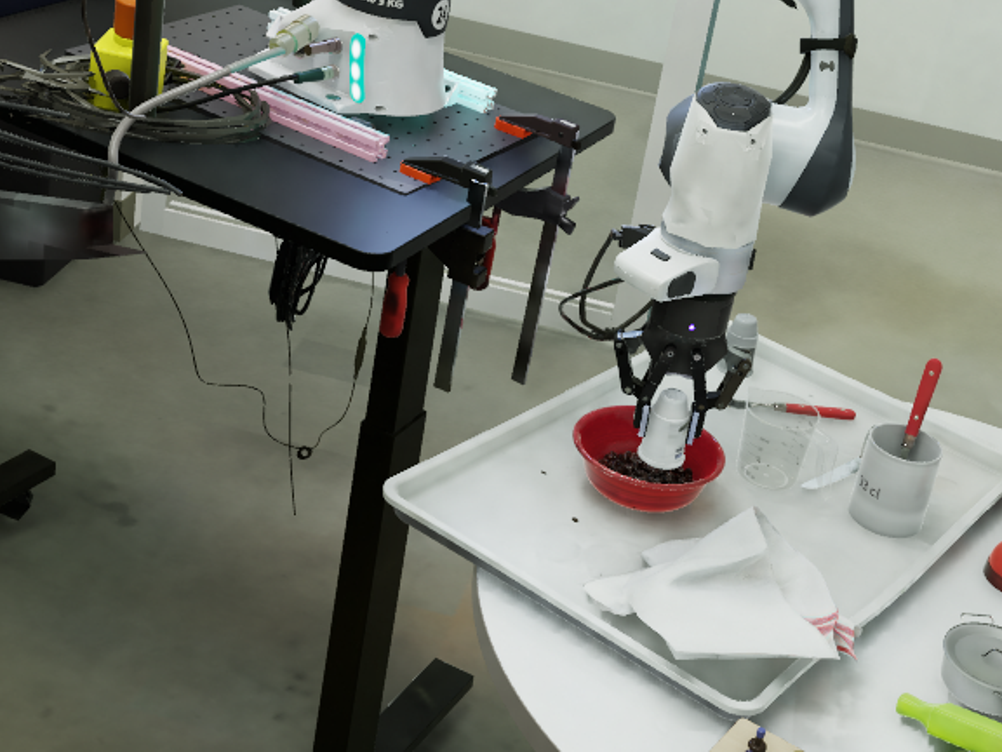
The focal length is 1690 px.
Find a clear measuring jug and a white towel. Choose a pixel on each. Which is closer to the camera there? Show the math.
Clear measuring jug: at (778, 432), depth ≈ 179.1 cm
White towel: at (726, 615), depth ≈ 150.7 cm
Compare the depths: 150.7 < 179.1
Answer: white towel
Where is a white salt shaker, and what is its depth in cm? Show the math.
Pixel: (668, 423)
Edges: (660, 468), (669, 388)
Size in pixels = sqrt((669 - 660)^2 + (468 - 388)^2) = 81 px
Real size ≈ 7.9 cm
Depth = focal length * real size / size in pixels = 1690 * 7.9 / 81 = 164.8 cm
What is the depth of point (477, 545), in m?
1.596
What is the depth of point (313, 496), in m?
2.949
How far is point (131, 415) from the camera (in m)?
3.078
